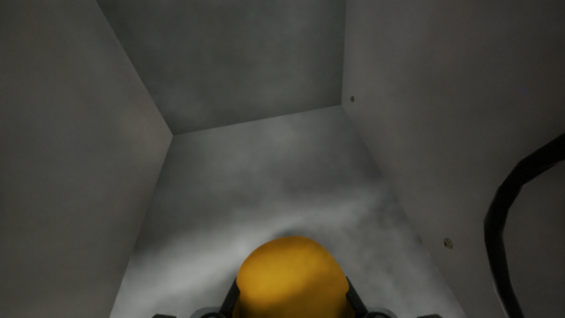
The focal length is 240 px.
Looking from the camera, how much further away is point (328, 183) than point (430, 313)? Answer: 8.4 centimeters
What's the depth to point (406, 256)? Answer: 17.5 centimeters
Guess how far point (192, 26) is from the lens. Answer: 24.3 centimeters
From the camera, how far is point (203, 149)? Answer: 29.7 centimeters
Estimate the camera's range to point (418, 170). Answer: 17.0 centimeters
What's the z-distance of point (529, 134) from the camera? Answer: 9.0 centimeters
